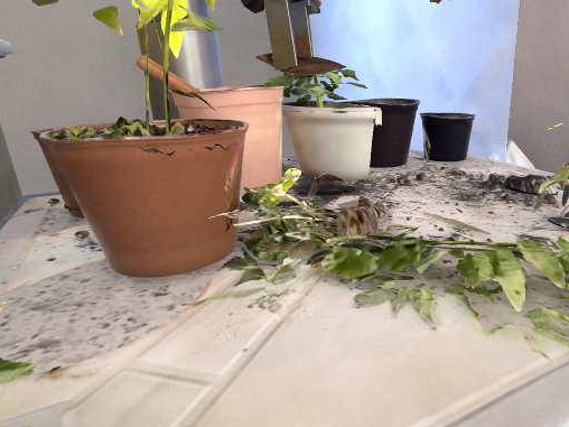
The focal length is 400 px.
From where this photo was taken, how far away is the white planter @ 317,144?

588mm.

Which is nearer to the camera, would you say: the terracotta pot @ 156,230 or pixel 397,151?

I'd say the terracotta pot @ 156,230.

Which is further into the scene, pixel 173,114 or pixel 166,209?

Pixel 173,114 is the more distant one.

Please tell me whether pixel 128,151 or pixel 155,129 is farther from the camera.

My answer is pixel 155,129.

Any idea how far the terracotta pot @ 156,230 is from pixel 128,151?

Around 60mm, point to point.

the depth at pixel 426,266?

It's 273mm away.

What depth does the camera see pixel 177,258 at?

Pixel 177,258 sits about 342mm away.

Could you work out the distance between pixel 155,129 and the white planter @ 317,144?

It's about 236mm.

